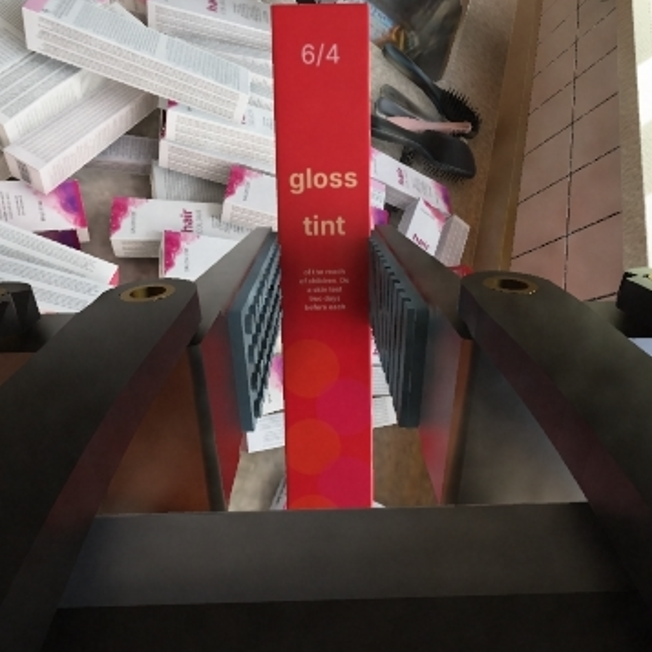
Is the black hair brush at (459, 161) more remote from the camera than the red box at (309, 154)?
a) Yes b) No
Answer: a)
What's the depth to the spot at pixel (422, 209)?
a) 48 centimetres b) 26 centimetres
Answer: a)
How much distance separates the camera from the spot at pixel (353, 388)?
a) 5 centimetres b) 11 centimetres
Answer: b)
What's the depth of the spot at pixel (360, 422) in this frame?
a) 36 centimetres b) 11 centimetres c) 65 centimetres d) 20 centimetres
Answer: b)
